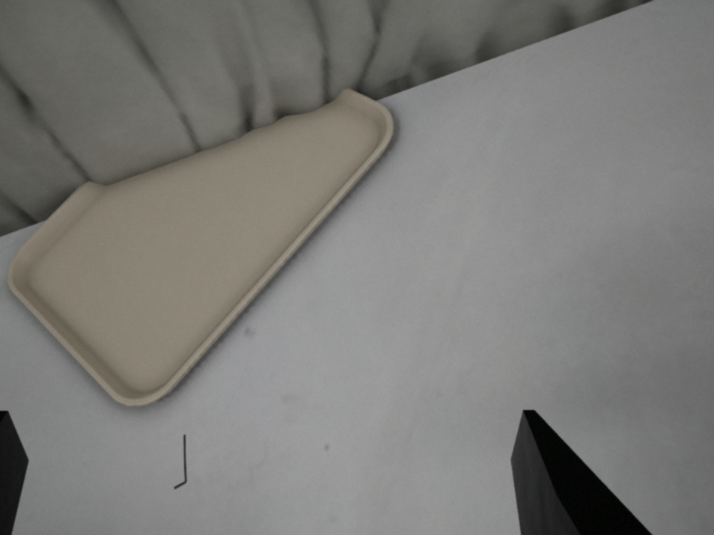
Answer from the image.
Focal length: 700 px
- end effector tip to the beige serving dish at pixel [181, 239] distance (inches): 15.8
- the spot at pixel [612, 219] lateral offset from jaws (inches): right 6.5
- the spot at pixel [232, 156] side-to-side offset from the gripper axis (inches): left 2.4
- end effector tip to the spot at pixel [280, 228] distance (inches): 14.5
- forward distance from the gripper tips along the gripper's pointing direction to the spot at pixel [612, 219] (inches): 10.7
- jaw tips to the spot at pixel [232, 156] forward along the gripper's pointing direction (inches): 15.4
